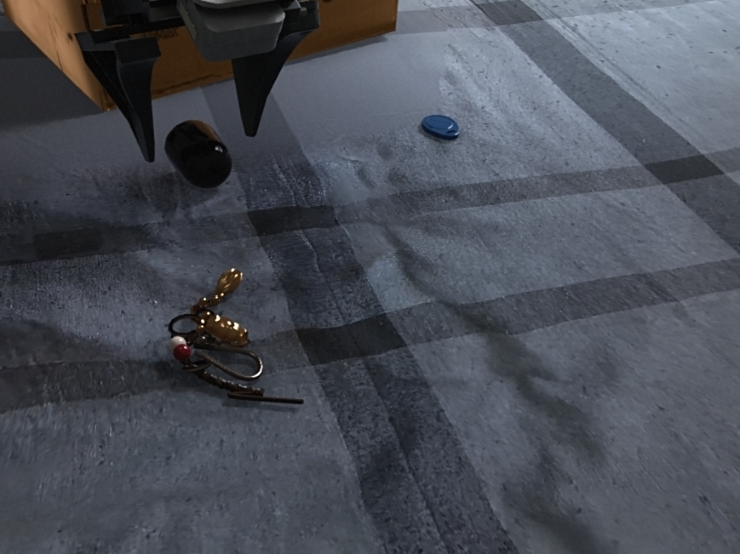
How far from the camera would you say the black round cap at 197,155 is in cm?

Approximately 52 cm.

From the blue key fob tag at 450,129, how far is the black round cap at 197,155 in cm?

Approximately 21 cm.

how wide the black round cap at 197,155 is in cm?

Approximately 5 cm.

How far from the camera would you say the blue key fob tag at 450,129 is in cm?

Approximately 63 cm.

